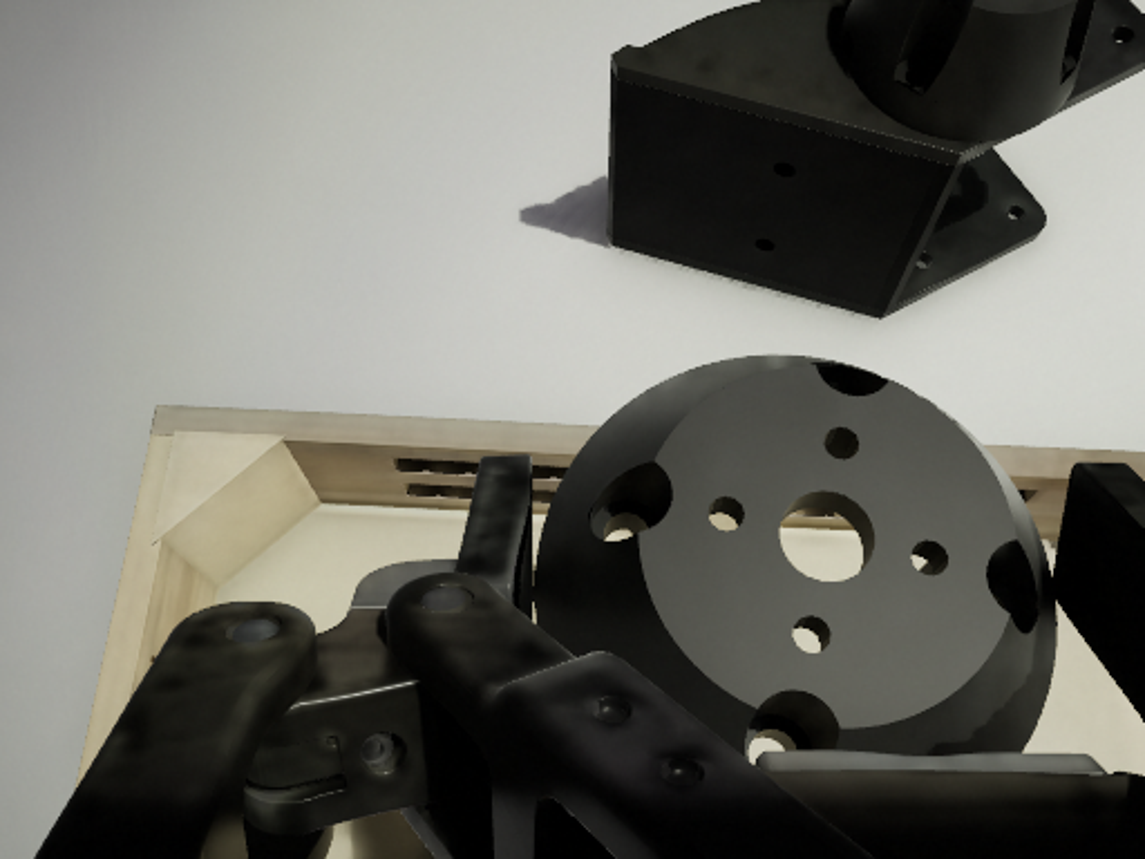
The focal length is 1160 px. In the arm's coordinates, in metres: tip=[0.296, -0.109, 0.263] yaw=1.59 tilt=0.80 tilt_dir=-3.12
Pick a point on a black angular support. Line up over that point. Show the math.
Black angular support: at (759, 90)
Going straight down, the gripper lands at: (690, 695)
Gap right in the picture ≈ 0.015 m
Gap up in the picture ≈ 0.141 m
Picture right, in the arm's axes = (cos(yaw), sin(yaw)) = (cos(1.59), sin(1.59)) = (-0.019, 1.000)
Picture up, in the arm's axes = (-sin(yaw), cos(yaw)) = (-1.000, -0.019)
Move = gap right · picture right + gap up · picture up = 0.015 · (-0.019, 1.000) + 0.141 · (-1.000, -0.019) = (-0.141, 0.012) m
Target = tip + move = (0.296, -0.109) + (-0.141, 0.012) = (0.155, -0.097) m
Length of the move = √((-0.141)² + 0.012²) = 0.142 m
Lined up before the move (within 0.02 m)? 0.142 ≥ 0.02, so no
